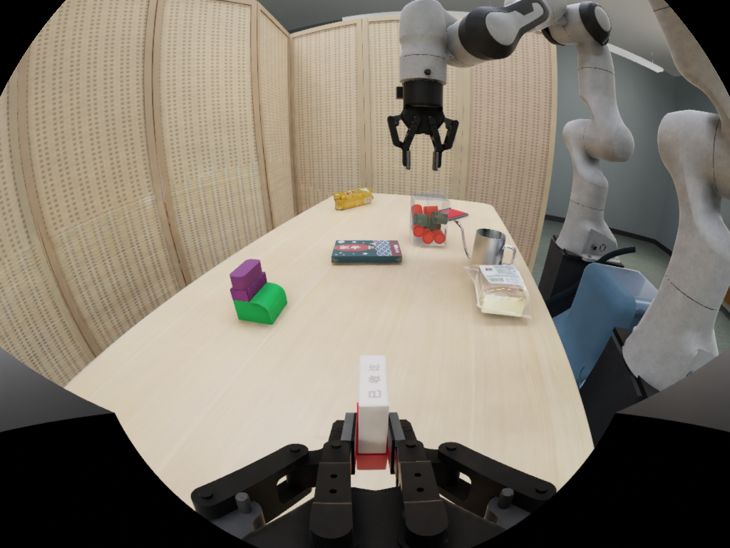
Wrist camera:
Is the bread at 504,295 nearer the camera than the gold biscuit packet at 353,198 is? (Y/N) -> Y
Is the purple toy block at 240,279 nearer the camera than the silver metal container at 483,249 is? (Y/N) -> Y
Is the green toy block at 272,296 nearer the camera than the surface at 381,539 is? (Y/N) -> N
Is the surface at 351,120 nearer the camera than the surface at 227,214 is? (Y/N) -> N
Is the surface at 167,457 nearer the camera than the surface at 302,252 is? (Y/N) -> Y
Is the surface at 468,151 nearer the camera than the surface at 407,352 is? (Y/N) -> N
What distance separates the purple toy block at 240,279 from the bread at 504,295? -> 39.3 cm
